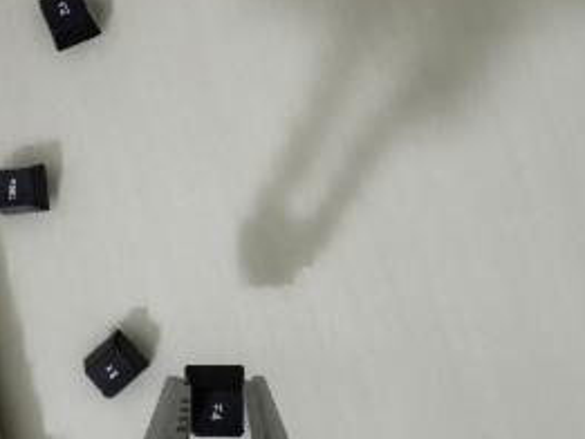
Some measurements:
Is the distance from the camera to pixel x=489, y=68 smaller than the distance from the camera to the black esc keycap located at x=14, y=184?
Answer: No
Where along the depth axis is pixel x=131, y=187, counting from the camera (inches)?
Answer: 5.5in
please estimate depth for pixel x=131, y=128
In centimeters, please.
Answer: 13.8cm
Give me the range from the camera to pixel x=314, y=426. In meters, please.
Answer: 0.160m
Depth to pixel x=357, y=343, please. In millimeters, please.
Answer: 161mm
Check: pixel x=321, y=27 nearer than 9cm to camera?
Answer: No
